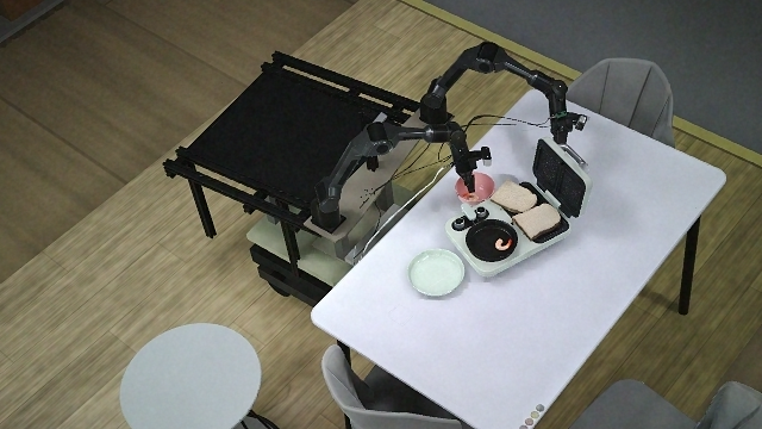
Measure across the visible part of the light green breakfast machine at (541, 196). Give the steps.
Real size ≈ 47.9 cm
Edges: (469, 262), (583, 160)
Apparent size = √((583 − 469)² + (262 − 160)²) = 153 px
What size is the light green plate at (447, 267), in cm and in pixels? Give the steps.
Real size ≈ 18.0 cm
Edges: (407, 272), (464, 272)
Apparent size = 464 − 407 = 57 px
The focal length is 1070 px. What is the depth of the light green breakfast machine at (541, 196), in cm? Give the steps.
Distance = focal length × real size ÷ apparent size = 1070 × 47.9 ÷ 153 = 335.0 cm
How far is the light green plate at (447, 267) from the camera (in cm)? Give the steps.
Distance = focal length × real size ÷ apparent size = 1070 × 18.0 ÷ 57 = 337.9 cm
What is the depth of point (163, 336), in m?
3.55
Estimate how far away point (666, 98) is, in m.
3.64
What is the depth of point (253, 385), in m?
3.39
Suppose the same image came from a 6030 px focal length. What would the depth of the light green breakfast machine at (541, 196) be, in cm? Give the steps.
Distance = focal length × real size ÷ apparent size = 6030 × 47.9 ÷ 153 = 1887.8 cm
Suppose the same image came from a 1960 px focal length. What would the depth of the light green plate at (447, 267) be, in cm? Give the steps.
Distance = focal length × real size ÷ apparent size = 1960 × 18.0 ÷ 57 = 618.9 cm
